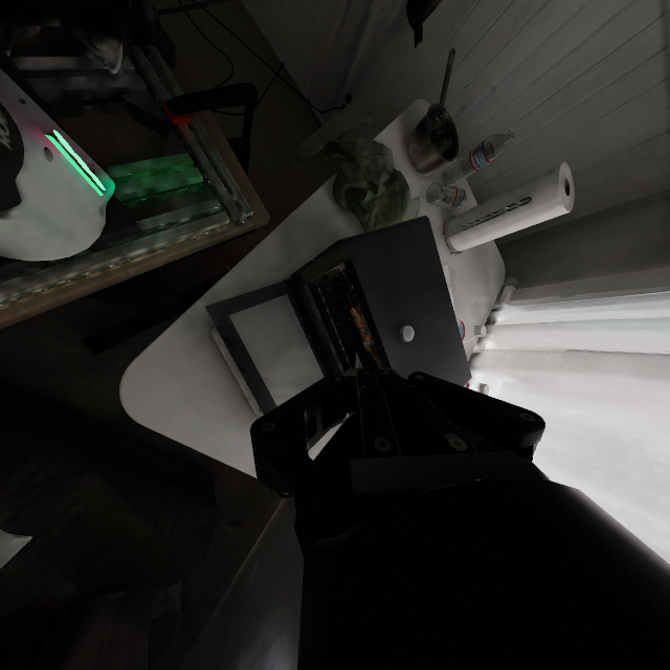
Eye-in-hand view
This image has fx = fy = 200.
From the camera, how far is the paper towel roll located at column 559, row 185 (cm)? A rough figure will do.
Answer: Maybe 48 cm.
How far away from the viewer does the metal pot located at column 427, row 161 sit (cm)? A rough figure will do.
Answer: It's roughly 61 cm from the lens.
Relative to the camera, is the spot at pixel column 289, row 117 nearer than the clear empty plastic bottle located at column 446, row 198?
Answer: nope
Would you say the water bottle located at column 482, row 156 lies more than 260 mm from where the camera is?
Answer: yep
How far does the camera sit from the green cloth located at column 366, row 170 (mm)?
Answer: That's 517 mm.
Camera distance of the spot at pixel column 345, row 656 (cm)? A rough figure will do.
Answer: Its depth is about 3 cm.
